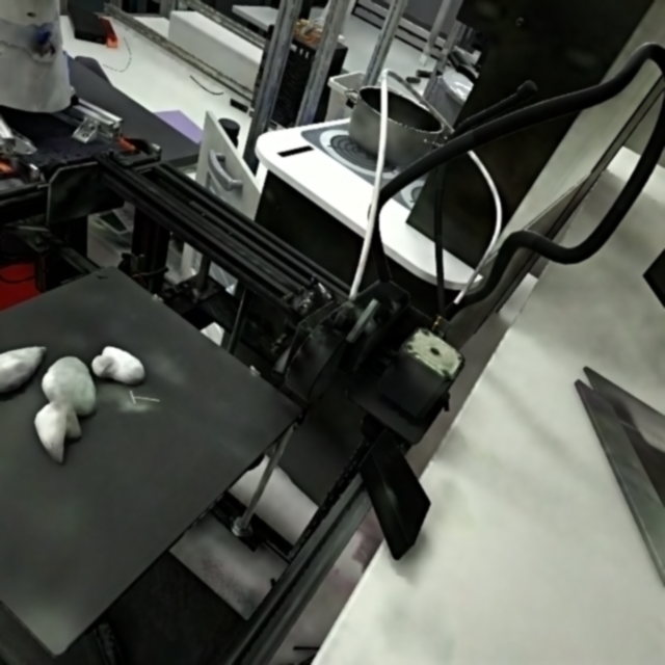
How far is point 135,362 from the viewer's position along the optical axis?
407mm

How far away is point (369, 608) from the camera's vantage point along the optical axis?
0.29m

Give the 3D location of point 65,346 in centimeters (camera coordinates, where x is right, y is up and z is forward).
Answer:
(-21.2, -1.1, 40.8)

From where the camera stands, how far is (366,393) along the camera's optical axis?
38.8 centimetres

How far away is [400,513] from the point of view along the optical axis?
1.018 feet

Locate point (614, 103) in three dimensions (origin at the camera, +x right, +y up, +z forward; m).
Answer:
(0.327, 0.266, 0.594)

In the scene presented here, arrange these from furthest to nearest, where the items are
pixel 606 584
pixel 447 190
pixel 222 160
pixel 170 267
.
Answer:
pixel 170 267 → pixel 222 160 → pixel 447 190 → pixel 606 584

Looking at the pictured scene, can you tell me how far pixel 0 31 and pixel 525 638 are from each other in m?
1.11

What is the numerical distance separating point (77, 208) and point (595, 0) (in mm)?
468

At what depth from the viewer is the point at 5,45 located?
870 millimetres

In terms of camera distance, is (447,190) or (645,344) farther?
(645,344)

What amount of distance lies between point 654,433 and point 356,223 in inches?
14.16

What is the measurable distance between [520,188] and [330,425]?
0.43 meters

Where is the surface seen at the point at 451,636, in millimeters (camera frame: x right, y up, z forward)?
(70, -178, 300)

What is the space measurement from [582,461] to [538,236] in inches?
8.21

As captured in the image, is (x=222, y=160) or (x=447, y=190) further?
(x=222, y=160)

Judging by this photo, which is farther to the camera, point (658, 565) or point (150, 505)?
point (658, 565)

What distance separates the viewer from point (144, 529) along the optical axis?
0.33 meters

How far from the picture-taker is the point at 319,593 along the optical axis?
76.7 cm

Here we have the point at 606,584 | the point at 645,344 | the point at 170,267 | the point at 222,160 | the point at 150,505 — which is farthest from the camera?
the point at 170,267

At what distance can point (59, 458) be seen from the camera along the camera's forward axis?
0.34 m

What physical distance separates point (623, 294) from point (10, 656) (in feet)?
2.86

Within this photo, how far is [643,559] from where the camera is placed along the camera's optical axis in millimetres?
391
